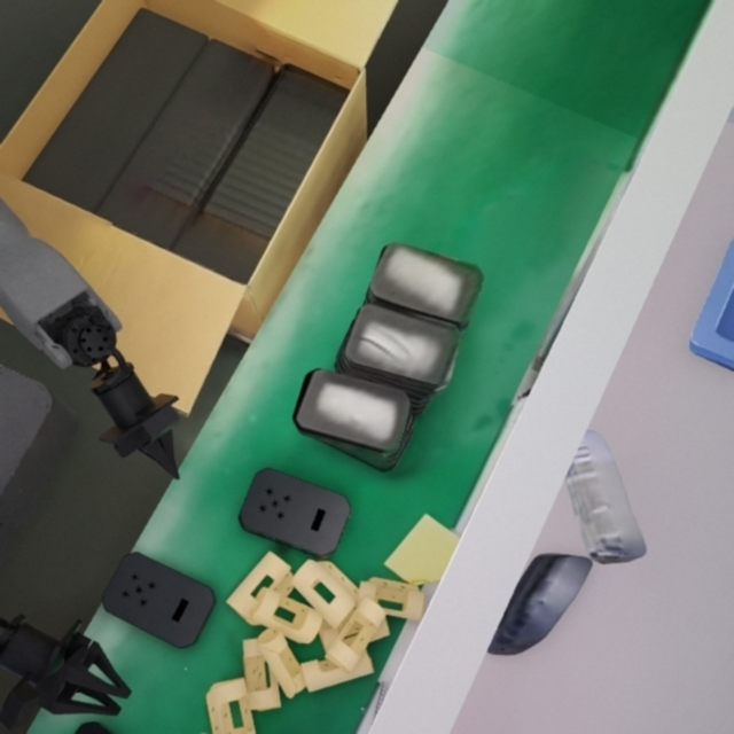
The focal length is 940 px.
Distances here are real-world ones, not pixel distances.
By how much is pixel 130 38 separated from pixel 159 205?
1.039ft

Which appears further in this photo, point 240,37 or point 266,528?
point 240,37

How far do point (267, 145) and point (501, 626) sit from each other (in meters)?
0.952

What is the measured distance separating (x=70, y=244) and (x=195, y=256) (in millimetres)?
183

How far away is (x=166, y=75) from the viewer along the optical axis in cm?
154.7

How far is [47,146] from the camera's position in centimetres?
150.9

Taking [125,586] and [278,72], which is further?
[278,72]

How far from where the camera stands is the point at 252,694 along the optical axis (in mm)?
1263

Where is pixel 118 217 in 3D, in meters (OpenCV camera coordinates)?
(-0.386, -0.233, 1.470)

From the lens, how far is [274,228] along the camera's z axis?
4.795ft

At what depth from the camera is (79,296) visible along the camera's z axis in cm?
126.3

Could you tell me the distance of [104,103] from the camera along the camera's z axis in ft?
5.026

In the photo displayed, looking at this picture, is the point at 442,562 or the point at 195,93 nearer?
the point at 442,562

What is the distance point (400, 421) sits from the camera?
125.0 centimetres

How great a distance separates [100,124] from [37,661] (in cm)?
84.1

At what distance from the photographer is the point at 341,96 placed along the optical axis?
60.30 inches

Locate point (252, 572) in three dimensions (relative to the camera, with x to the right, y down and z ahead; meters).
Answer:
(-0.159, 0.286, 1.314)
